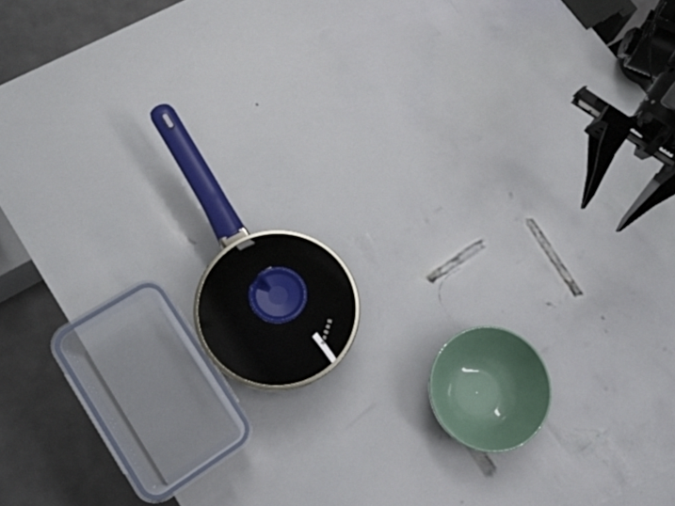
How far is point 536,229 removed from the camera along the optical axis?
82.6cm

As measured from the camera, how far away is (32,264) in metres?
1.431

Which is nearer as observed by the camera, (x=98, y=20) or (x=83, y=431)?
(x=83, y=431)

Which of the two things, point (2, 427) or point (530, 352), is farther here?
point (2, 427)

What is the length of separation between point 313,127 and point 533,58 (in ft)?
1.020

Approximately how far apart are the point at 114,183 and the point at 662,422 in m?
0.681

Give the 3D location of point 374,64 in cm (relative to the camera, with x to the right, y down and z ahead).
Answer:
(4.7, -24.0, 87.9)

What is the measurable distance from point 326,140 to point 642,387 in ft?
1.552

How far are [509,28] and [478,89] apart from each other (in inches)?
4.23

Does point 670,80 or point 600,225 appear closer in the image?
point 670,80

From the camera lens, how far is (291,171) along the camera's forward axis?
2.704 feet

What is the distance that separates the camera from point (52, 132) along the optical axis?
81.6 centimetres

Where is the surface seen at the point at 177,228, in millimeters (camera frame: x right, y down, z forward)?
(-179, -28, 792)

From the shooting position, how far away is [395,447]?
735mm

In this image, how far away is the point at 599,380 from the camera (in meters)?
0.774

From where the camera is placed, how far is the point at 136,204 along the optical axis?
0.797m

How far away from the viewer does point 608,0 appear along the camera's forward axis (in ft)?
3.071
